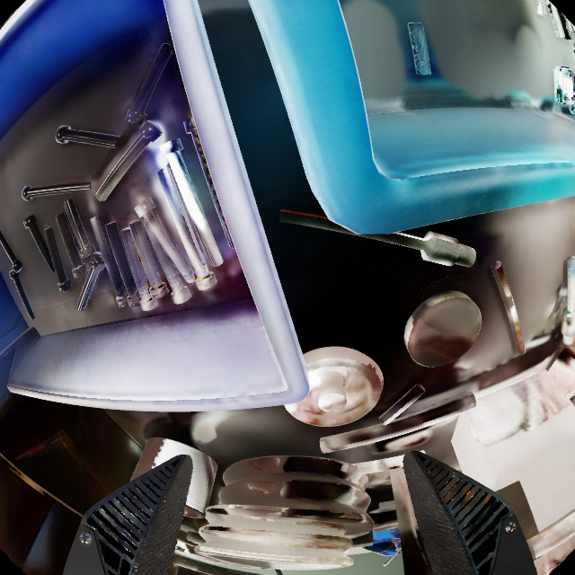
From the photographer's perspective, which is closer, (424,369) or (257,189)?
(257,189)

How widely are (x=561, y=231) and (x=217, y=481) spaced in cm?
46.8

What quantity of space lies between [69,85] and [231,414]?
27.8 cm

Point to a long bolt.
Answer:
[113, 142]

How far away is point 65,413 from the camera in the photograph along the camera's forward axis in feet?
0.606

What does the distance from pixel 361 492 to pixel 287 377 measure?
0.733ft

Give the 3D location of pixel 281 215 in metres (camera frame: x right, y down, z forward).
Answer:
(-0.003, -0.036, 0.130)

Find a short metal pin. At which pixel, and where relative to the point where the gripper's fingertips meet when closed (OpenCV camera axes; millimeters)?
(393,411), offset (82, 34, 78)

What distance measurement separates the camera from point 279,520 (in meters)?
0.168

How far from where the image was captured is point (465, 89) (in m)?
0.073

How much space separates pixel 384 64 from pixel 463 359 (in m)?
0.203

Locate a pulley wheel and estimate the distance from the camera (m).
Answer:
(267,550), 0.140 m

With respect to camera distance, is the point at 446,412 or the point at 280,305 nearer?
the point at 280,305

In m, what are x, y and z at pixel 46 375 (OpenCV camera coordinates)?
(-0.178, 0.065, 0.133)

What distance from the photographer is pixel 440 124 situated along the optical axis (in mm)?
68

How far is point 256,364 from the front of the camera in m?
0.111

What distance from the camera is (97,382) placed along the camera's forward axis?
121 mm

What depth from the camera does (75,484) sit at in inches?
6.18

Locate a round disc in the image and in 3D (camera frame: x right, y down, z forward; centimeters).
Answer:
(448,339), at (10.4, 3.3, 14.9)

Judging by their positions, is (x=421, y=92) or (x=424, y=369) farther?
(x=424, y=369)

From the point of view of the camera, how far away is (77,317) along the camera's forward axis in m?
0.168
